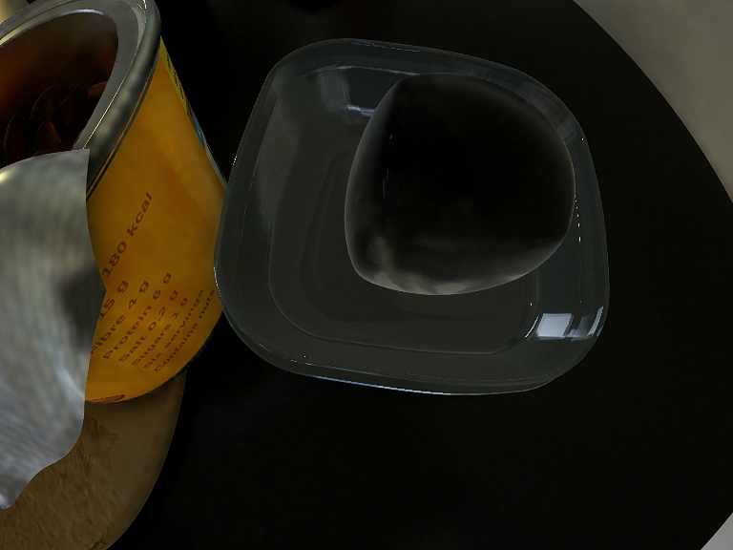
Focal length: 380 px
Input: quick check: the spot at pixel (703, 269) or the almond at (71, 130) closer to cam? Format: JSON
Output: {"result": "almond at (71, 130)"}
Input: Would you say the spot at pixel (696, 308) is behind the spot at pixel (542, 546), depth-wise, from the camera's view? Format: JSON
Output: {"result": true}
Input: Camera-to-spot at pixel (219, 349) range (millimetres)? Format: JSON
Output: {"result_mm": 98}
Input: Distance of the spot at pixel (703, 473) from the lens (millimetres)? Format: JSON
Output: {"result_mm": 88}
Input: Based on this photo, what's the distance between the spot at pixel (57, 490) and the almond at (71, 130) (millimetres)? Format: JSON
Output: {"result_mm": 100}
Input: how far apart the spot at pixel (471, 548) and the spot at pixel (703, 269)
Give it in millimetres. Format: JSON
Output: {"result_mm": 141}
